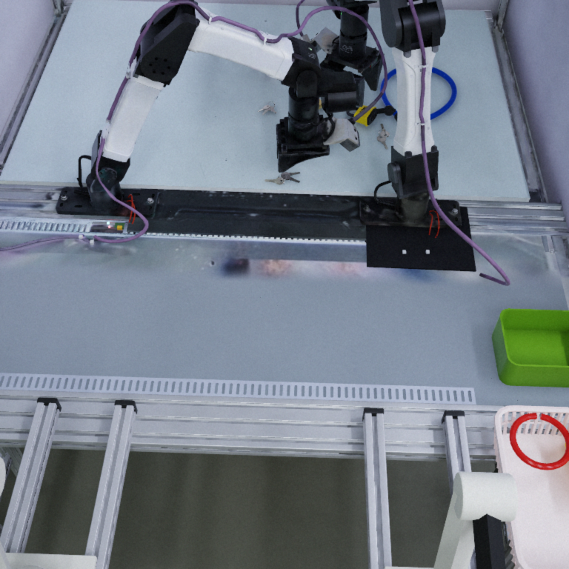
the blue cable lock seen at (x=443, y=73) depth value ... 1.75 m.
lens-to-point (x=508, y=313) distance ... 1.26 m.
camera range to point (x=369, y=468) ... 1.10 m.
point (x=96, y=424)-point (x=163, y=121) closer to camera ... Point (x=96, y=424).
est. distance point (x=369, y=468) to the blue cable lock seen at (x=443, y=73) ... 1.05 m.
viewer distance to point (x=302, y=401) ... 1.20 m.
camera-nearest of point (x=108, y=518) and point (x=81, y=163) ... Point (x=108, y=518).
